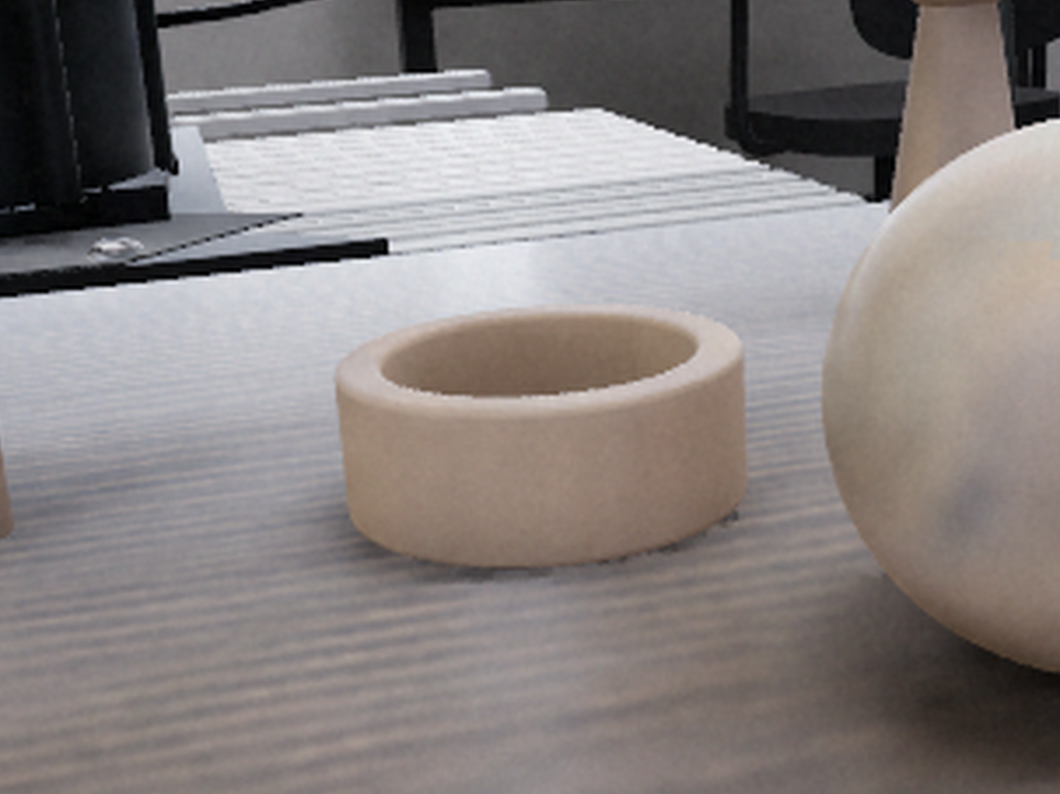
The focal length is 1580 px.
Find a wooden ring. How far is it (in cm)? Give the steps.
Position in the image: (582, 442)
Edge pixels: (343, 450), (744, 421)
Apparent span = √((744 − 343)² + (450 − 421)²) = 402 px
True span ≈ 3.8 cm
Distance from the camera = focal length × true span / apparent span = 1580 × 3.8 / 402 = 14.9 cm
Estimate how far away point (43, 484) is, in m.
0.174
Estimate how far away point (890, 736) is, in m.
0.111
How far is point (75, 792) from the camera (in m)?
0.110
